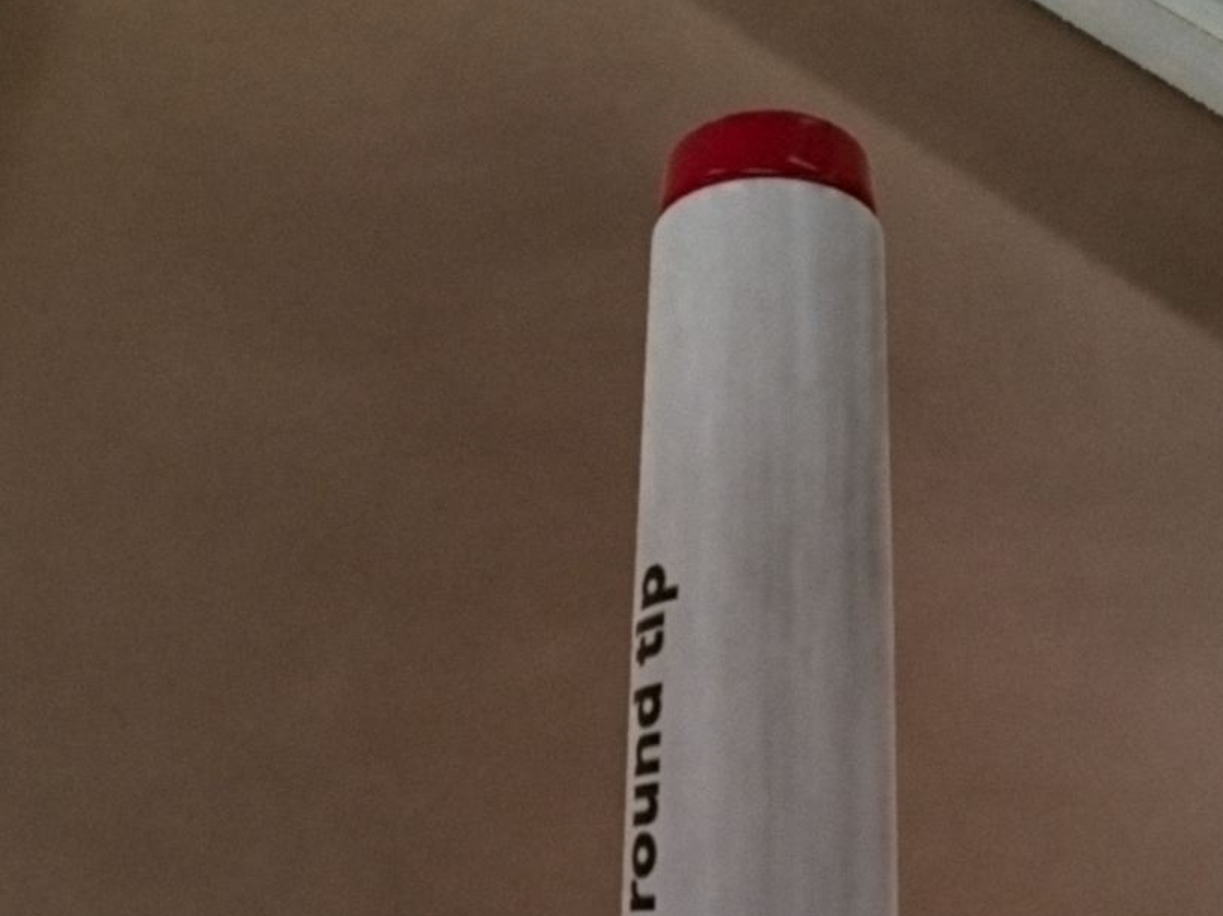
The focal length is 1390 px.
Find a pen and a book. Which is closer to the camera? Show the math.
Pen: at (778, 729), depth ≈ 7.2 cm
Book: at (1093, 9), depth ≈ 25.9 cm
Comparison: 7.2 < 25.9
Closer: pen
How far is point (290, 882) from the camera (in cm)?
23.0
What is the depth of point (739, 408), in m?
0.076
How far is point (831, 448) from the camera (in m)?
0.076
